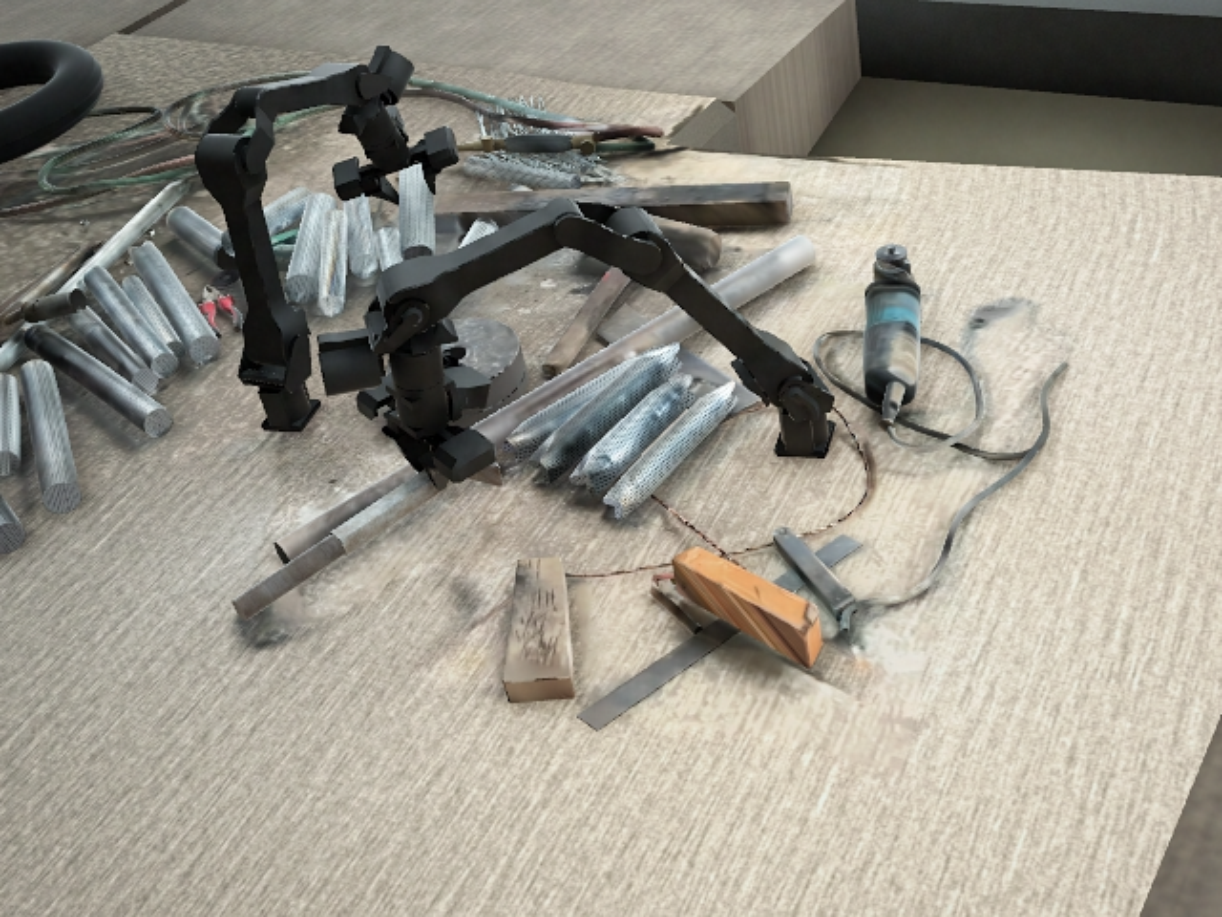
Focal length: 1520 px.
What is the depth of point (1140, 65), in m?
2.797
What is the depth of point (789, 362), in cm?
173.4
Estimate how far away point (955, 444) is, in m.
1.787
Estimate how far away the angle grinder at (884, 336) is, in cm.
186.7
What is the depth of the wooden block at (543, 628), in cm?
164.9
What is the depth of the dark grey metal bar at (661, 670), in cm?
167.6
